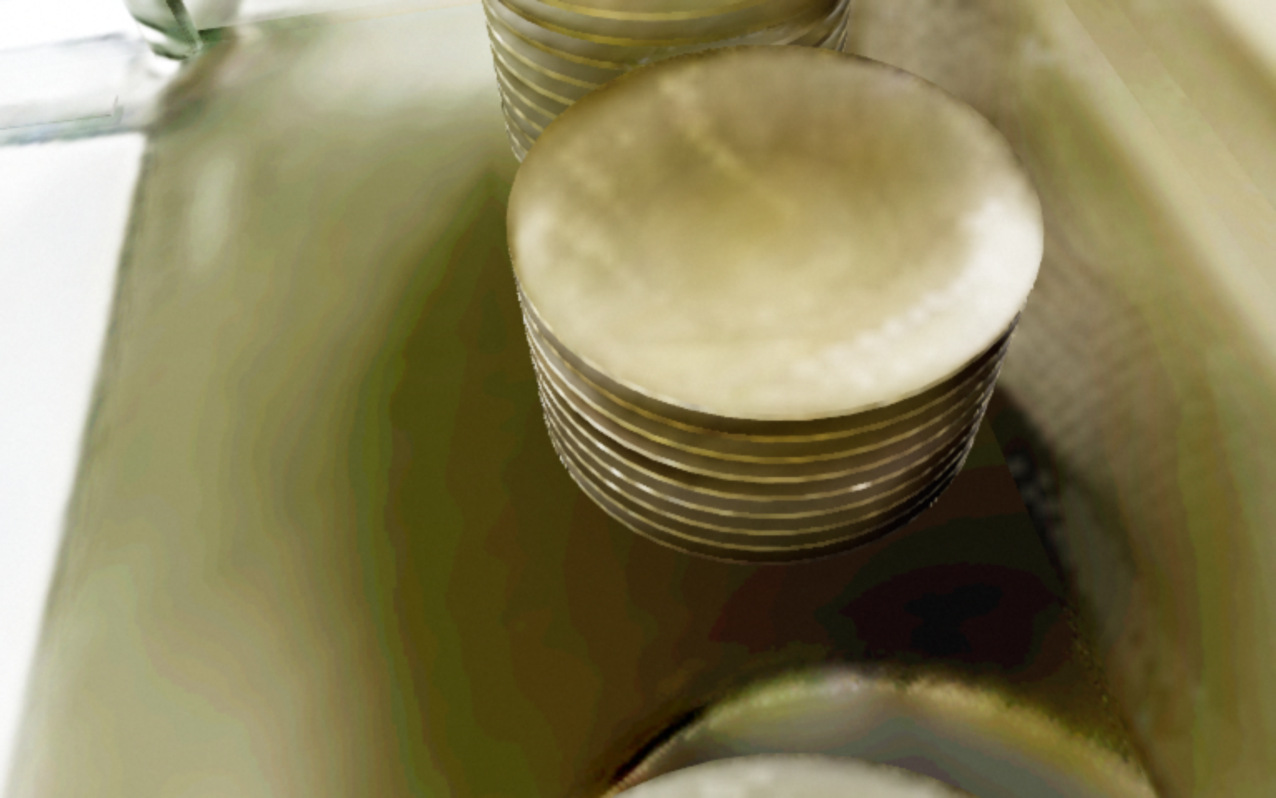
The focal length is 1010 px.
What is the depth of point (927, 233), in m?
0.268
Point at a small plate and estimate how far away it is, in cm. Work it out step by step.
Position in the image: (637, 256)
Edge pixels: (507, 232), (1042, 232)
Size in pixels = 1042 - 507 = 535 px
Physical size ~ 13.6 cm
Depth = focal length * physical size / size in pixels = 1010 * 13.6 / 535 = 25.7 cm
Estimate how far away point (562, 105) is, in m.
0.348
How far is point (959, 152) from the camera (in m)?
0.276
